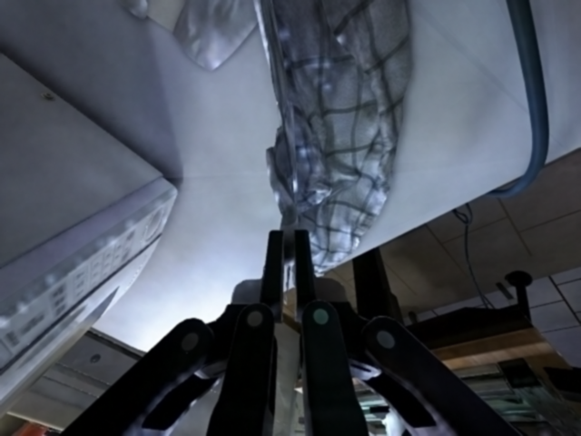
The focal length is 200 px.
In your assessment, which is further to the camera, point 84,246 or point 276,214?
point 276,214

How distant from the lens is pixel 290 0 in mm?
129

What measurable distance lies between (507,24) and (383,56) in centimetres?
8.2

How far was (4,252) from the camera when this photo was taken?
5.03 inches

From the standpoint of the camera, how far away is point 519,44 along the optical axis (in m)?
0.132

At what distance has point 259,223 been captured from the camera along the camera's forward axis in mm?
279

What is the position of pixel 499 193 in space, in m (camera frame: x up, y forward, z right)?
(0.027, 0.223, 0.236)

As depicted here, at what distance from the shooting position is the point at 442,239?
108.8 centimetres

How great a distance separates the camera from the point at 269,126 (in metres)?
0.204

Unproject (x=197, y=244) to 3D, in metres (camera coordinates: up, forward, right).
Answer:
(-0.044, 0.328, -0.154)

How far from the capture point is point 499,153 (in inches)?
7.13

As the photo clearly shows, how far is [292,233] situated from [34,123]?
265 millimetres

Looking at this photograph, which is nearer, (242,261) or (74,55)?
(74,55)

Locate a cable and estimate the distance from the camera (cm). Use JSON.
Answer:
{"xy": [541, 137], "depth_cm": 15.4}

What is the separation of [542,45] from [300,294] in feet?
0.791

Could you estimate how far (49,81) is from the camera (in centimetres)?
21.7

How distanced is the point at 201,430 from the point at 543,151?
1562 mm

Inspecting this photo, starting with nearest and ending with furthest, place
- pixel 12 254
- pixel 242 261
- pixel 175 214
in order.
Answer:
1. pixel 12 254
2. pixel 175 214
3. pixel 242 261
